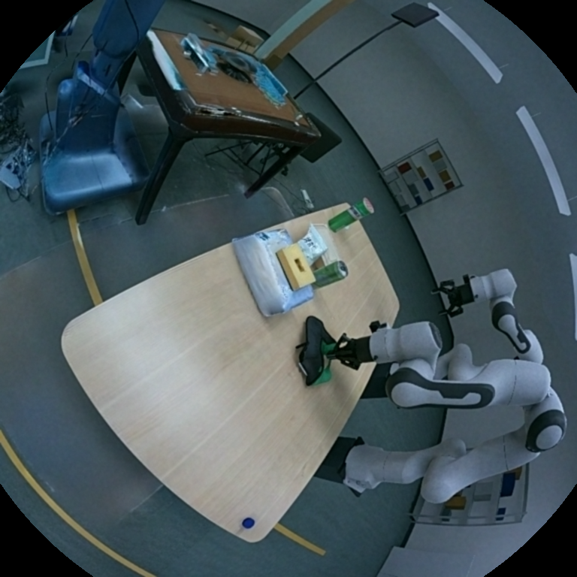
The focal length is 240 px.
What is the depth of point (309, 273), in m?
0.592
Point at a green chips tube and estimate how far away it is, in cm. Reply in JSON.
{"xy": [345, 215], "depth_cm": 95.7}
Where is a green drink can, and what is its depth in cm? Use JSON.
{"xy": [327, 274], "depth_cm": 70.4}
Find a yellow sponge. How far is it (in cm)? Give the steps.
Pixel: (291, 259)
Edge pixels: (286, 246), (303, 286)
Span in pixels = √((303 - 286)² + (286 - 246)²) = 43 px
Real span ≈ 10.3 cm
Distance = focal length · real span / span in pixels = 240 · 10.3 / 43 = 57.5 cm
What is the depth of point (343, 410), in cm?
73.4
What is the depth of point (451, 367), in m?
0.803
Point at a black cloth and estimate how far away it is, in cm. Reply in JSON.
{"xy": [315, 327], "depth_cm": 72.5}
